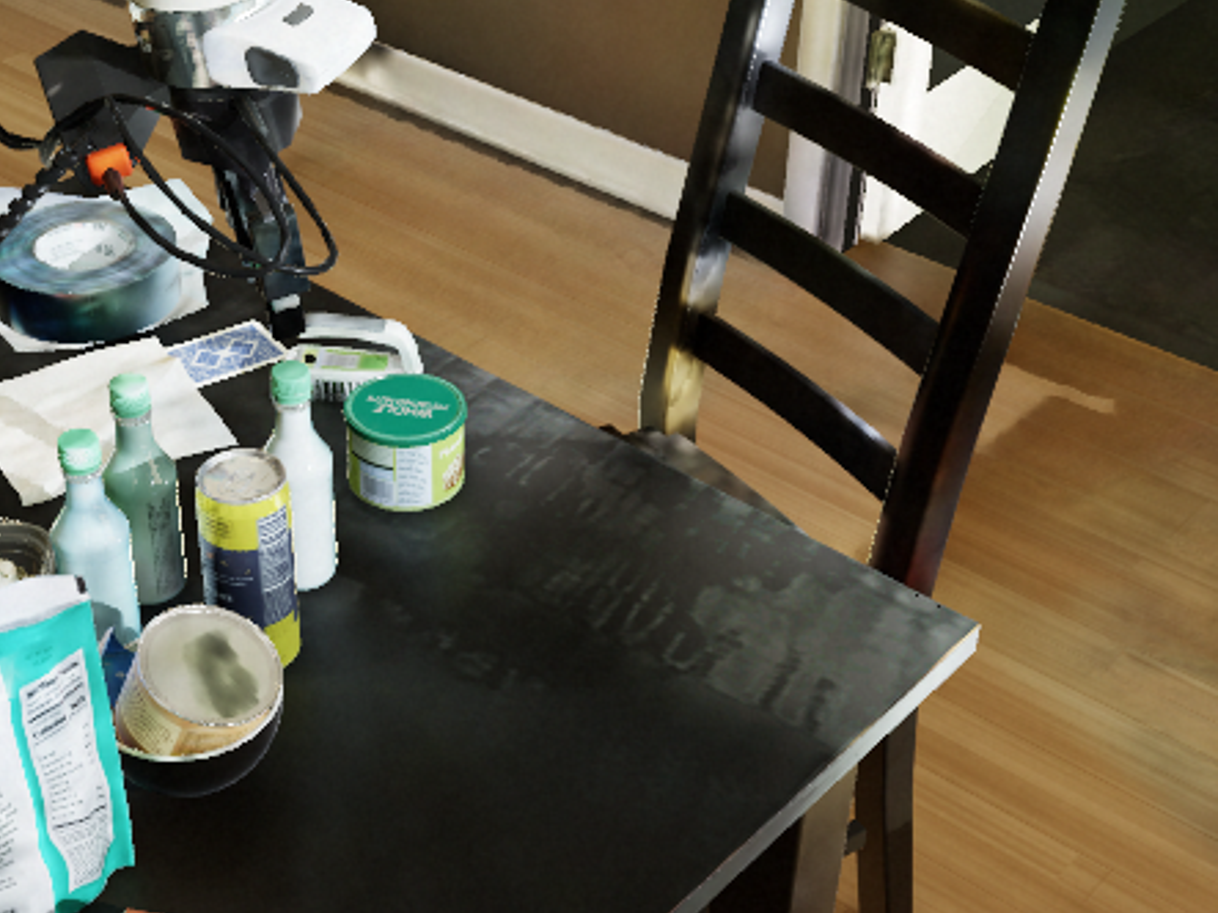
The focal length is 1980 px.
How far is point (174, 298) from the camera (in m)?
1.625
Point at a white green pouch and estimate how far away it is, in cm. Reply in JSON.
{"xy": [31, 859], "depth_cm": 106.9}
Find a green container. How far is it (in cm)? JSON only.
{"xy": [383, 405], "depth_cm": 141.1}
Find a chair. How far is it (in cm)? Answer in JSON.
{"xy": [969, 207], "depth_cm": 162.0}
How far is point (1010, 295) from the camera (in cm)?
159.2
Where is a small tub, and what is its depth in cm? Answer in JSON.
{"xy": [141, 724], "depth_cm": 112.8}
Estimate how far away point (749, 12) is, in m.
1.792
